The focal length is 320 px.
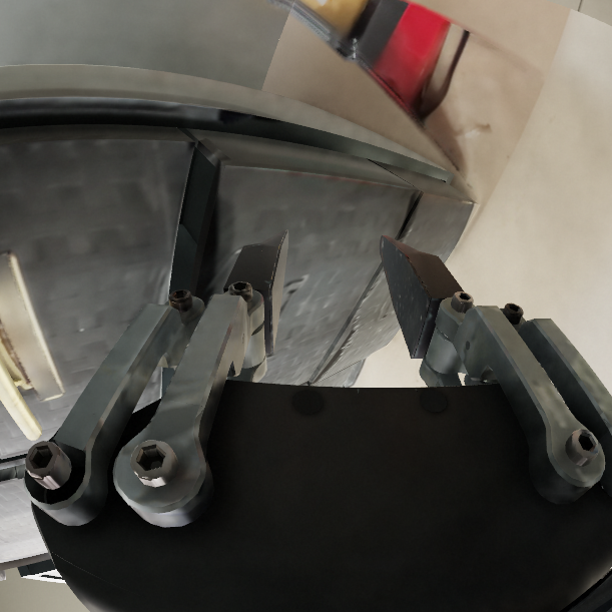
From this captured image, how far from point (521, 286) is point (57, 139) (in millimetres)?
484

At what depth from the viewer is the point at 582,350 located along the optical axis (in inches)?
12.35

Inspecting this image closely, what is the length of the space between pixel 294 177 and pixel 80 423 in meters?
0.15

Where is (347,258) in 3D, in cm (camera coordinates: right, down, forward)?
(3.2, -3.7, 24.9)

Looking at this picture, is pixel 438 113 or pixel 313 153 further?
pixel 438 113

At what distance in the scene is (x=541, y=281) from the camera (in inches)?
13.60

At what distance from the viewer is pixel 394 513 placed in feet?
0.10

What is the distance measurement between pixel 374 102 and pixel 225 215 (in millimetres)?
461

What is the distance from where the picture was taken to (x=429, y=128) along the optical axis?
408 millimetres

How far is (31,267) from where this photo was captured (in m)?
0.12

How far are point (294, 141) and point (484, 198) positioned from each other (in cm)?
30.8

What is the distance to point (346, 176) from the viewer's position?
0.18 meters

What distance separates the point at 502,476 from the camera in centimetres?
3.5

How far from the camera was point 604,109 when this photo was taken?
0.717 feet

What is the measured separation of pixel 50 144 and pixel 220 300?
12.1 cm

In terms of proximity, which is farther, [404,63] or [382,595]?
[404,63]

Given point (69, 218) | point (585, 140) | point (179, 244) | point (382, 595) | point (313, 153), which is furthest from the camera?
point (179, 244)

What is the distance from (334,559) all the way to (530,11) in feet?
1.85

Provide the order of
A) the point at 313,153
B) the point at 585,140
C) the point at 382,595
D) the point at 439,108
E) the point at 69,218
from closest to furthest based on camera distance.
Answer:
the point at 382,595, the point at 69,218, the point at 313,153, the point at 585,140, the point at 439,108

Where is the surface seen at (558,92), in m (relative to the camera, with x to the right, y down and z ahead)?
(0.328, -0.264, 0.256)

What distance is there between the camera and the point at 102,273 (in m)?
0.16

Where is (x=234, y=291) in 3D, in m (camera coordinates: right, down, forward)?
(-0.015, -0.003, 0.067)

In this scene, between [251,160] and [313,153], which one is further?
[313,153]
